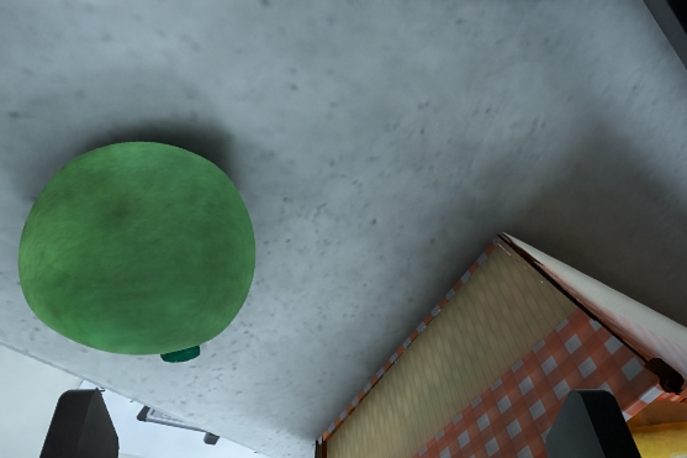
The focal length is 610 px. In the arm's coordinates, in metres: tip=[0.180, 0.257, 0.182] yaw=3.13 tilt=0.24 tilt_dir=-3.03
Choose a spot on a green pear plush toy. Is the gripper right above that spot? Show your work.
Green pear plush toy: at (144, 242)
Going straight down, the gripper lands at: (254, 148)
Offset right in the picture ≈ -0.036 m
Offset up in the picture ≈ 0.004 m
Picture right, in the arm's axes = (cos(yaw), sin(yaw)) = (cos(3.13), sin(3.13)) = (-1.000, 0.012)
Picture up, in the arm's axes = (-sin(yaw), cos(yaw)) = (-0.012, -1.000)
Move = offset right × picture right + offset up × picture up = -0.036 × (-1.000, 0.012) + 0.004 × (-0.012, -1.000) = (0.036, -0.004) m
Target = tip + move = (0.180, 0.257) + (0.036, -0.004) = (0.216, 0.253) m
Distance to move = √(0.036² + (-0.004)²) = 0.036 m
Lined up (within 0.02 m)? 0.036 ≥ 0.02, so no
